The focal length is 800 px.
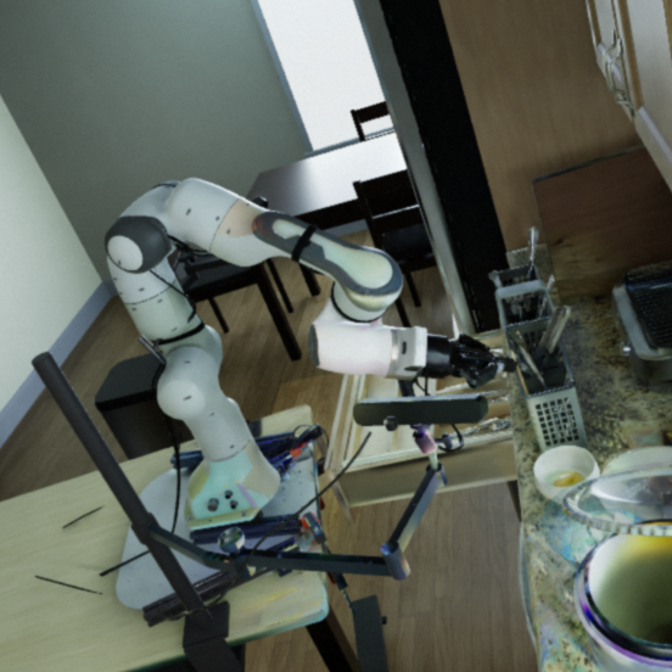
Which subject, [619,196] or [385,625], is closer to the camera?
[619,196]

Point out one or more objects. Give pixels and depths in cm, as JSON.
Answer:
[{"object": "glass pie dish", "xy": [670, 502], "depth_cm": 103.2}, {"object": "fridge door", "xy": [376, 38], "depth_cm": 177.3}]

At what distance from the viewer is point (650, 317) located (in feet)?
5.22

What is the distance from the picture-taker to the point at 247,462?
168.6 cm

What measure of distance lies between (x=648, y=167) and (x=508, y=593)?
132.8 cm

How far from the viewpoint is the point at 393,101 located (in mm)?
1844

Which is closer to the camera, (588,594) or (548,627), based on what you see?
(588,594)

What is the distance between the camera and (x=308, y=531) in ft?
5.50

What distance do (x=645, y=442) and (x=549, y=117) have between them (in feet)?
2.53

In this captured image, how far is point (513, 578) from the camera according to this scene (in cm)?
243.6

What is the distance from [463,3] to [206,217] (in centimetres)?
78.8

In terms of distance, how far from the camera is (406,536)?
3.734ft

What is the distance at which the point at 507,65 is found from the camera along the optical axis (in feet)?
5.71

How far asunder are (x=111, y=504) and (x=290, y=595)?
0.66 metres

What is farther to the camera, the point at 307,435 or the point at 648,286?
the point at 307,435

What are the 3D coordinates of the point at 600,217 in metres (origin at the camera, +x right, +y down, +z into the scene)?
(0.581, -0.261, 1.761)

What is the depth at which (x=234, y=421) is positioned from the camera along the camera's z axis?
64.84 inches

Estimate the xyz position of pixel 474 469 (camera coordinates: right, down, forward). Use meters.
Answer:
(0.298, 0.287, 1.738)
